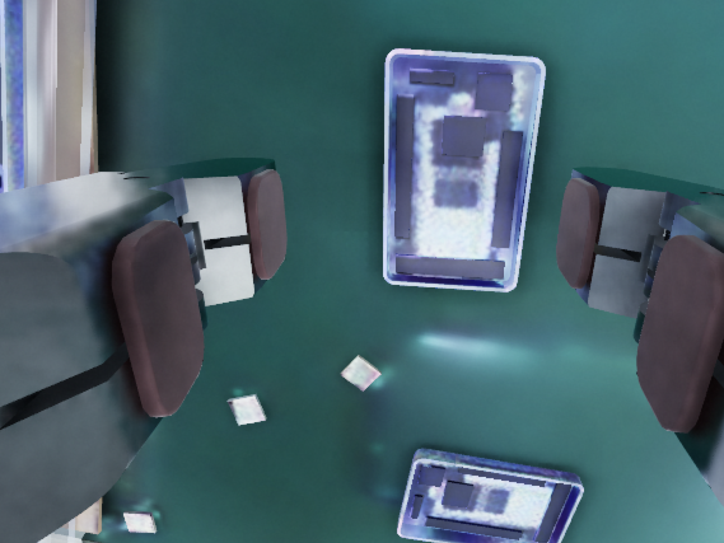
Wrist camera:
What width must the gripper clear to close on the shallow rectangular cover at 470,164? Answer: 6.6 centimeters.
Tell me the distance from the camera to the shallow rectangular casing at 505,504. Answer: 26.5 centimeters.
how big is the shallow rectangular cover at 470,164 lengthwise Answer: 10.2 centimeters.
